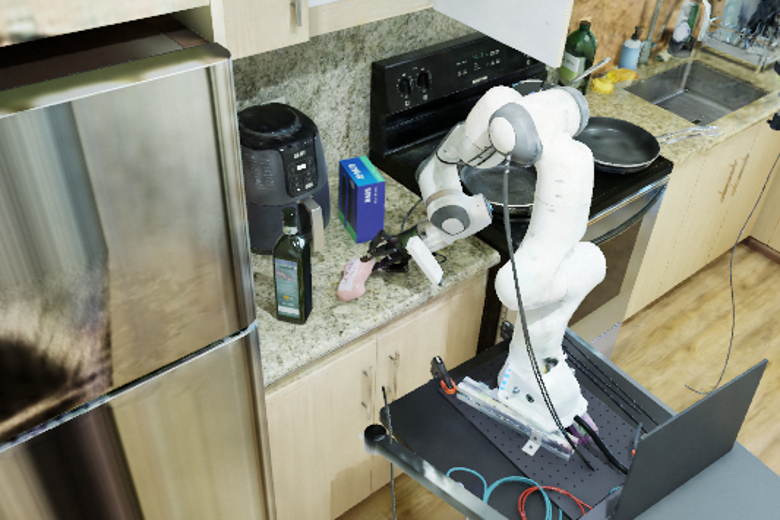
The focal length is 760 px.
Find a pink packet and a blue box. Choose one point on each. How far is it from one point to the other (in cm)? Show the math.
Pink packet: pixel (353, 273), depth: about 192.0 cm
Blue box: pixel (363, 207), depth: about 204.1 cm
Offset across the image: about 18.0 cm
Depth offset = 204.1 - 192.0 = 12.1 cm
Straight-line distance = sqrt(offset across the image^2 + depth offset^2) = sqrt(18.0^2 + 12.1^2) = 21.7 cm
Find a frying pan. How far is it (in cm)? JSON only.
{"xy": [609, 153], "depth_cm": 249.2}
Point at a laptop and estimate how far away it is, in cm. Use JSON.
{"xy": [688, 504], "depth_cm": 154.8}
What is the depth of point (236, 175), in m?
1.163
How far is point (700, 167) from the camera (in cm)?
288.5
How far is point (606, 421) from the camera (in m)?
1.833
